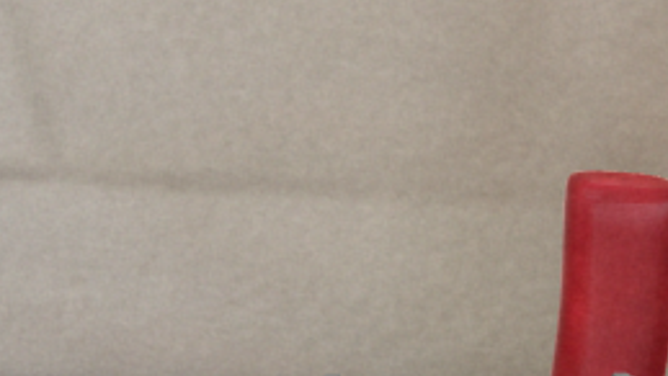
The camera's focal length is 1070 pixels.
Give me the range from the camera to the surface at (148, 356).
Options: 153.2 cm | 70.6 cm | 332.4 cm | 32.5 cm
32.5 cm

Where along the depth axis is the surface at (127, 233), counting from the camera?
Options: 50.7 cm | 29.9 cm
29.9 cm

Estimate depth: the surface at (117, 101).
Options: 246.6 cm | 118.8 cm | 27.6 cm | 57.3 cm
27.6 cm

The surface at (117, 101) and the surface at (127, 233): distance?
Options: 6.9 cm | 4.1 cm | 2.5 cm | 1.5 cm
4.1 cm

From this vantage point, how far off is the surface at (292, 269)?
Options: 62.8 cm | 14.2 cm | 29.9 cm | 6.7 cm
29.9 cm

Is the surface at (442, 73) more than 50 cm from where the picture was taken?
Options: Yes | No
No

Estimate depth: the surface at (125, 99).
Options: 15.5 cm | 27.5 cm
27.5 cm

Depth to the surface at (352, 191), please.
Options: 56.5 cm | 28.1 cm
28.1 cm

